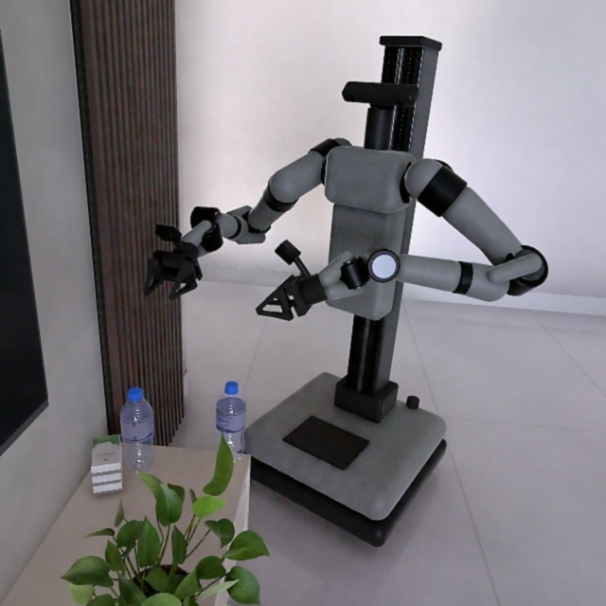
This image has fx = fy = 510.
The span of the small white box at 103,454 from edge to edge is 2.3 inches.
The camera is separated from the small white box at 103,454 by 42.3 inches.
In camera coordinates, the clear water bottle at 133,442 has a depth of 43.3 inches.
